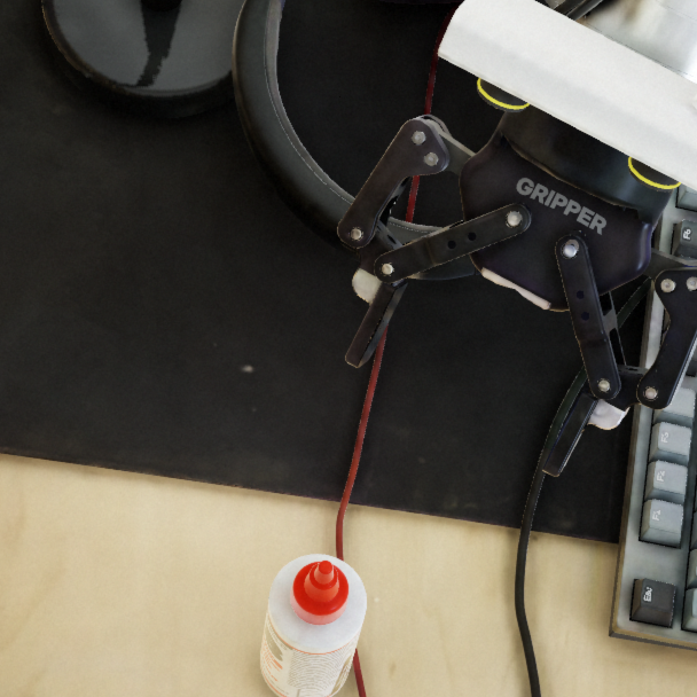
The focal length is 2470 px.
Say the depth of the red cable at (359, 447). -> Close to 1162 millimetres.
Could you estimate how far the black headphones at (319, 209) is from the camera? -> The depth is 1155 millimetres.
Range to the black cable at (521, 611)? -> Looks like 1140 millimetres.
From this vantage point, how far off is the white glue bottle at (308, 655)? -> Estimated at 1039 millimetres.
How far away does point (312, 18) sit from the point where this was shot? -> The depth is 1253 millimetres.
